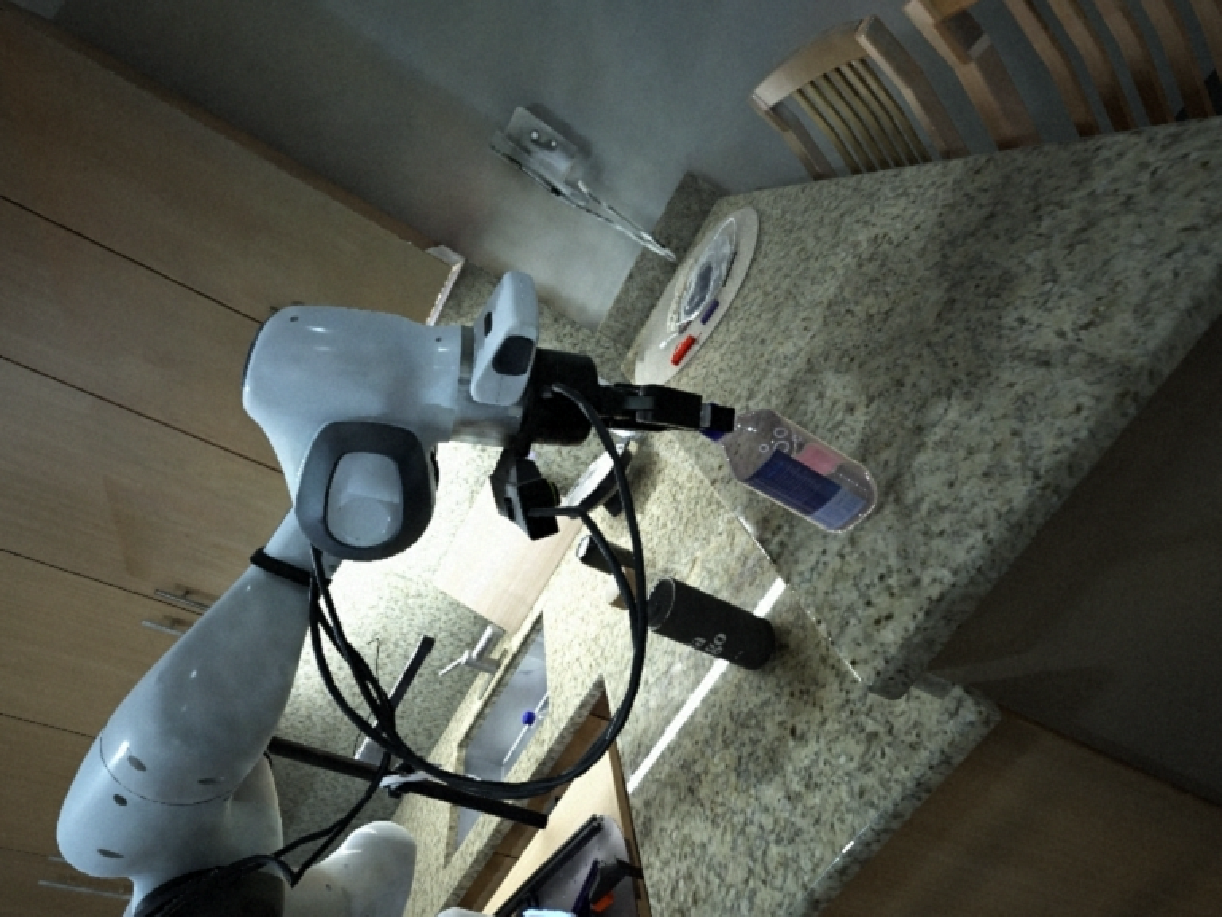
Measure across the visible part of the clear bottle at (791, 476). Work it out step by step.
Actual span ≈ 6.8 cm
Edge pixels: (775, 502), (816, 437)
Apparent span = √((816 − 775)² + (502 − 437)²) = 77 px
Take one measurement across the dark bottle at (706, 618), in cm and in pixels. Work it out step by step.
Actual span ≈ 7.0 cm
Edge pixels: (695, 649), (715, 597)
Apparent span = √((715 − 695)² + (649 − 597)²) = 56 px
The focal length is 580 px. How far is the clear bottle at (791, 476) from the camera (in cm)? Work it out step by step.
Distance = focal length × actual span / apparent span = 580 × 6.8 / 77 = 51.2 cm
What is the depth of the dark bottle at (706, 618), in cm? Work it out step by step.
Distance = focal length × actual span / apparent span = 580 × 7.0 / 56 = 72.5 cm
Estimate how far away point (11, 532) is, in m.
1.21
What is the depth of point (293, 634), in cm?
49.3
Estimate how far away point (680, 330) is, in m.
1.22
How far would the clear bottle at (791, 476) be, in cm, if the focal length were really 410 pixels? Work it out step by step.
Distance = focal length × actual span / apparent span = 410 × 6.8 / 77 = 36.2 cm
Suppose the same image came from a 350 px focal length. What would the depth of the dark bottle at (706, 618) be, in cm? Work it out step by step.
Distance = focal length × actual span / apparent span = 350 × 7.0 / 56 = 43.8 cm
